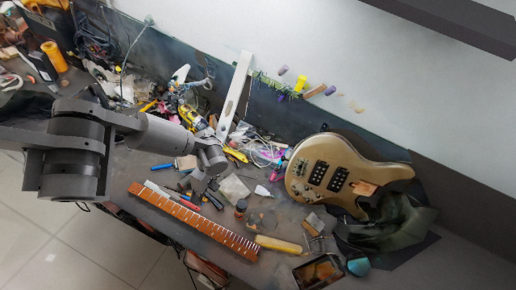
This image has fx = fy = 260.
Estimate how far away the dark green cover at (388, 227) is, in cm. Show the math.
Real size: about 19.2 cm
Edge pixels: (376, 206), (401, 248)
Size in the image = sqrt((401 - 376)^2 + (248 - 206)^2) = 49 px
Depth = focal length * real size / size in the image = 260 * 19.2 / 49 = 101.9 cm
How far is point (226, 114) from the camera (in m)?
1.03
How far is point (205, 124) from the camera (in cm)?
98.6
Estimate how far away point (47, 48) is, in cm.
116.7
